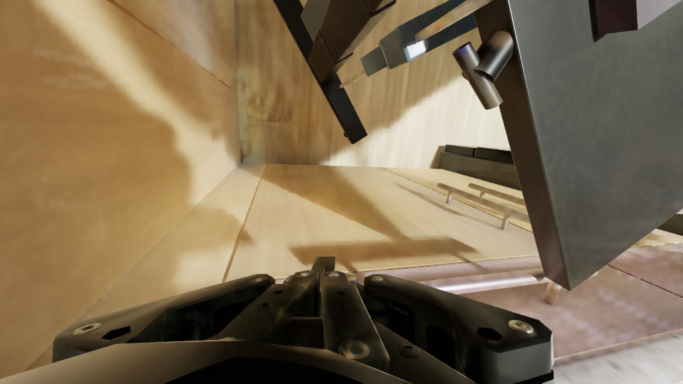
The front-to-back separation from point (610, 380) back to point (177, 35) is 19.9 cm.
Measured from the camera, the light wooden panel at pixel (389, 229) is 33.3 cm away.
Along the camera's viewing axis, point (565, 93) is 12.0 cm out.
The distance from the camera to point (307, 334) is 6.1 cm.
